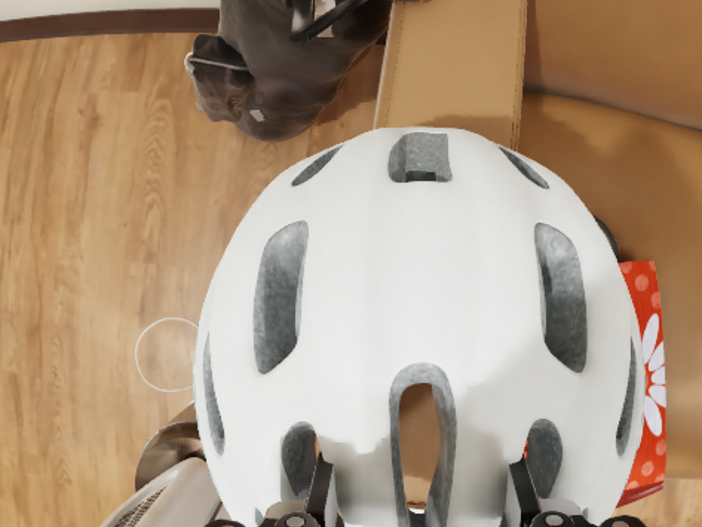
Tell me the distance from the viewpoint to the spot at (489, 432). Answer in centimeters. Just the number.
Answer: 15.5
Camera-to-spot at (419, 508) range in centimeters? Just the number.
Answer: 35.0
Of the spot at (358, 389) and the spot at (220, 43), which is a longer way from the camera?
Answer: spot at (220, 43)
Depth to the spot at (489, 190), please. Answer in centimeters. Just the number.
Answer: 18.0
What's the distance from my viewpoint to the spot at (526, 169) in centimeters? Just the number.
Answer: 21.5
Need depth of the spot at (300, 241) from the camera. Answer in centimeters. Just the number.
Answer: 19.4
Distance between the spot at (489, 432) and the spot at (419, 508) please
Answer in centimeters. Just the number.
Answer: 23.0
